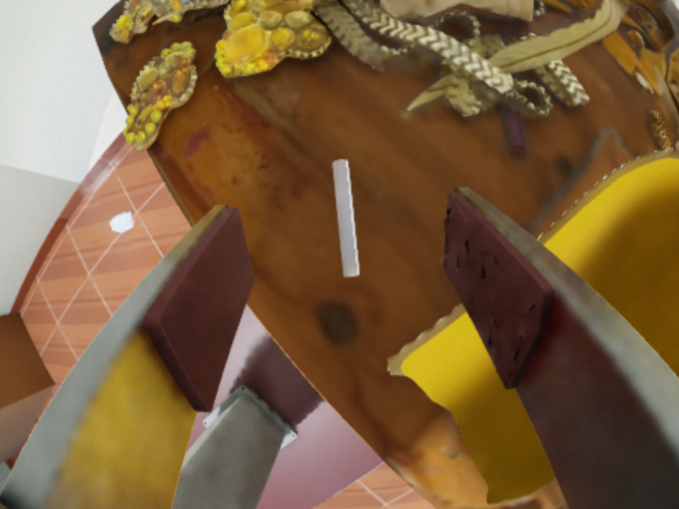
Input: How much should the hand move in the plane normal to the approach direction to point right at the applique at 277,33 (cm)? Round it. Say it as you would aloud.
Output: Left by three centimetres / up by seven centimetres
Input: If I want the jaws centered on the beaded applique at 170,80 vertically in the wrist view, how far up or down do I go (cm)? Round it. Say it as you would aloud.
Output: Up by five centimetres
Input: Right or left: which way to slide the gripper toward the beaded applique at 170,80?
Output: Left
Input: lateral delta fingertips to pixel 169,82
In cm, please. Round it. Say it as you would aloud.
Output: Left by ten centimetres
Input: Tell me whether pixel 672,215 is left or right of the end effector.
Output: Right
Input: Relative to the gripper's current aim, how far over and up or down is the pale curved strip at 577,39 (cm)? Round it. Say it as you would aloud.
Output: Right by fourteen centimetres / up by nine centimetres
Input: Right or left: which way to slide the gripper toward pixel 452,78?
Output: Right
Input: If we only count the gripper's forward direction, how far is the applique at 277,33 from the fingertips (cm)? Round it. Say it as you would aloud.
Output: Eleven centimetres
